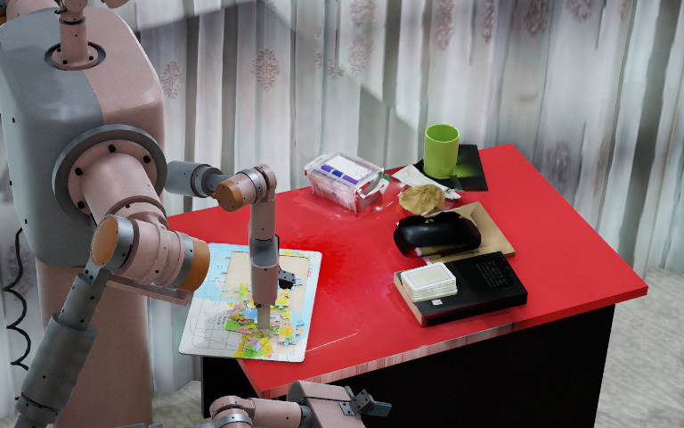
Input: So how far away from us is the thick black book seen at 484,286 in this picture?
Output: 2.90 m, roughly.
Input: Give an estimate of the overall length of the black glasses case seen at 434,234.
Output: 0.16 m end to end.
Input: What's the camera depth reading for the black glasses case seen at 434,234?
Output: The depth is 2.98 m.
